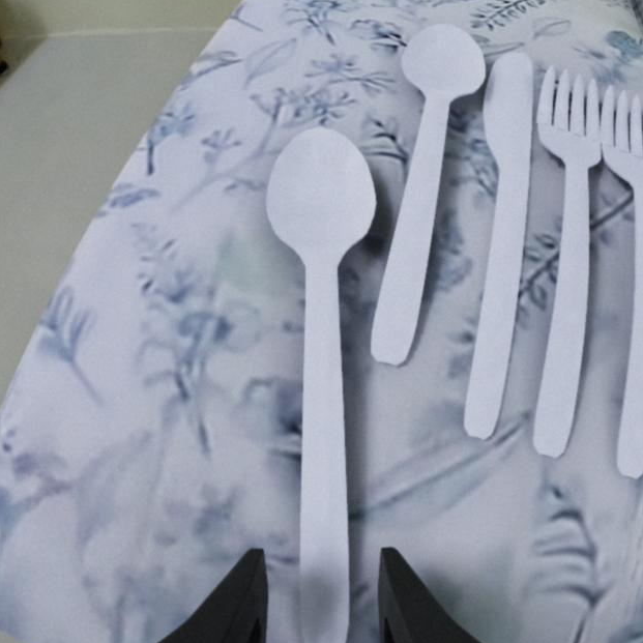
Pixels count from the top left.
forward fingertip travel left to the white plastic fork near (640, 389) (metres):
0.037
gripper-frame up/down to the white plastic fork near (640, 389) (metres; use signs: + is down):
-0.026
jaw tips to the white plastic spoon near (335, 182) forward along the approach axis (metres):
0.088
jaw tip to the spot at (323, 132) distance (metres):
0.131
vertical TCP jog to the white plastic spoon near (335, 182) in wrist frame (metres; positive means down):
-0.072
the white plastic fork near (640, 389) left-right relation to gripper:
right
the white plastic spoon near (335, 182) sideways distance from gripper (metres; positive means left):
-0.003
